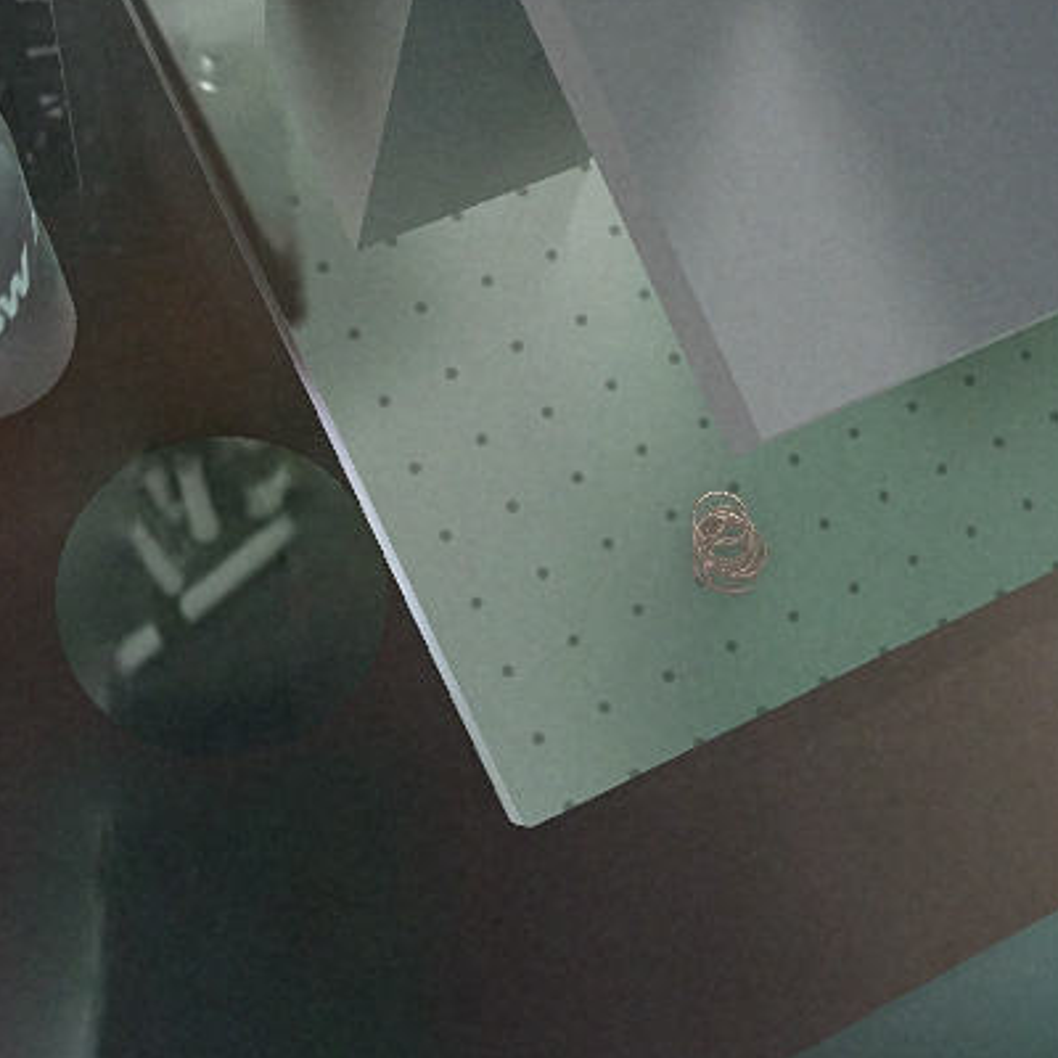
Prompt: the dark green round container, width
Say it as you would aloud.
Response: One hundred three millimetres.

Prompt: Can you tell how far the dark green round container is from the camera? Say it as you would aloud.
Response: Five hundred twenty-nine millimetres.

